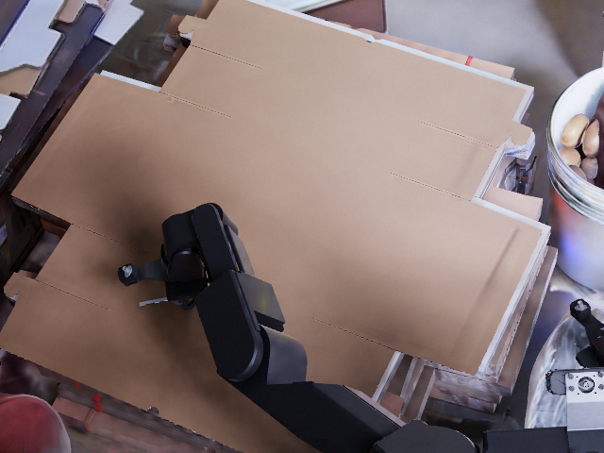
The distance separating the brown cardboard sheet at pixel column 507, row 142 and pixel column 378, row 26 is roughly 0.65 metres.
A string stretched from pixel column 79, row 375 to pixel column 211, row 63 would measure 0.67 metres.
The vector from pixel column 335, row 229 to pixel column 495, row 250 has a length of 0.27 metres.
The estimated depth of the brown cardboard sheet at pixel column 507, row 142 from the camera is 2.52 metres.
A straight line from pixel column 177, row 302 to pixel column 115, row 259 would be 0.18 metres long.
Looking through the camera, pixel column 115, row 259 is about 2.45 metres away.
